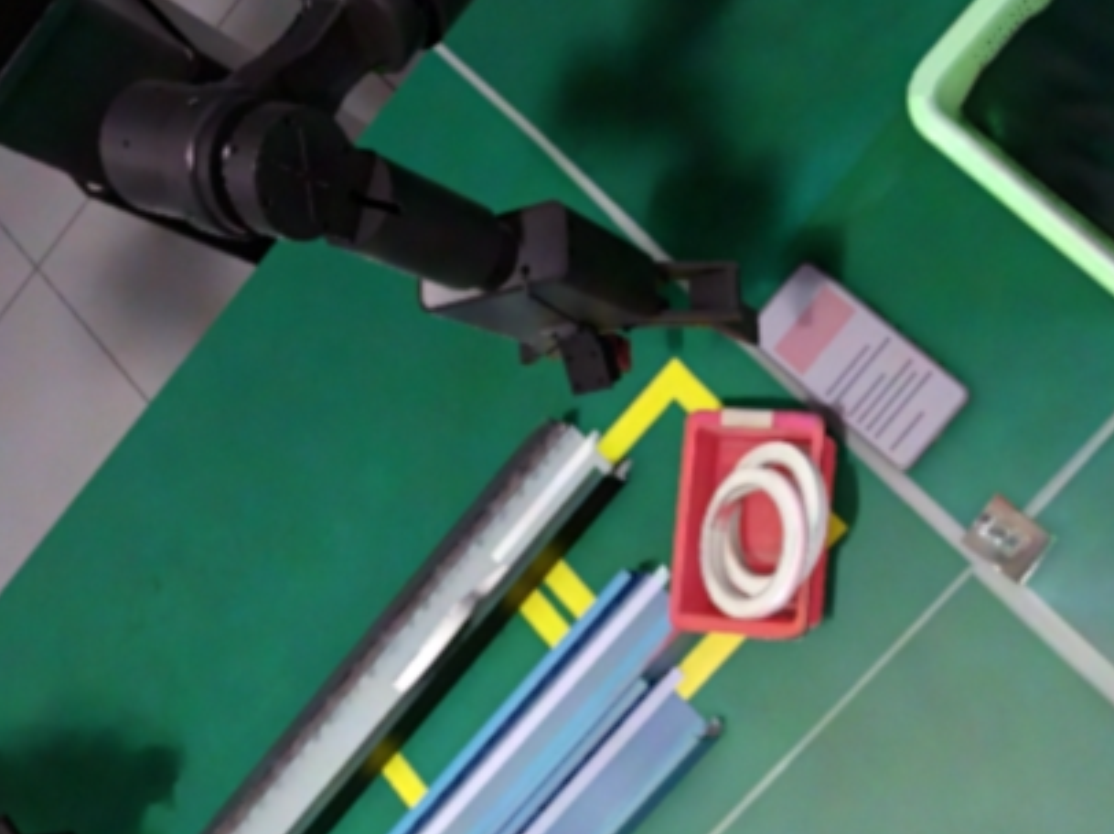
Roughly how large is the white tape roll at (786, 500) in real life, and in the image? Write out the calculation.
Real size ≈ 9.9 cm
Edges: (744, 616), (765, 469)
Size in the image = √((765 - 744)² + (616 - 469)²) = 148 px
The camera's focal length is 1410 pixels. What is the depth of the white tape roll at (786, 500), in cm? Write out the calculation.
Depth = focal length · real size / size in the image = 1410 · 9.9 / 148 = 94.3 cm
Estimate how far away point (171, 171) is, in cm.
60.3
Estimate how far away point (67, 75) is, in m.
1.090
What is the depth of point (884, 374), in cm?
95.5
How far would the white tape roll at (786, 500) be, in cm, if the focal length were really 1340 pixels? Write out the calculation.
Depth = focal length · real size / size in the image = 1340 · 9.9 / 148 = 89.6 cm
